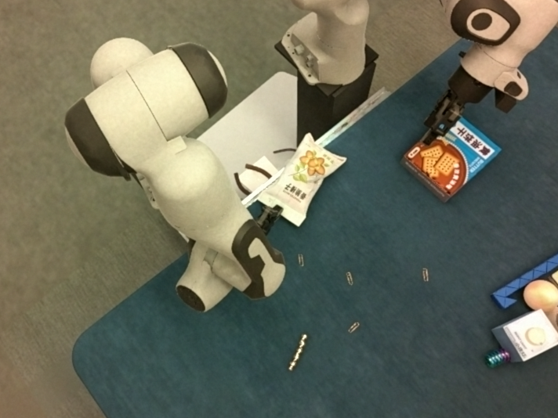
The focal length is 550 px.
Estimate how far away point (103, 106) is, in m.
0.669
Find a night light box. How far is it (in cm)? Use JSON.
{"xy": [533, 336], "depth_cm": 107.5}
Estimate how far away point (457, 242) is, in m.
1.220
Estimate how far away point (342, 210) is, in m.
1.281
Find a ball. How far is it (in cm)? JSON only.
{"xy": [535, 291], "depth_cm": 111.2}
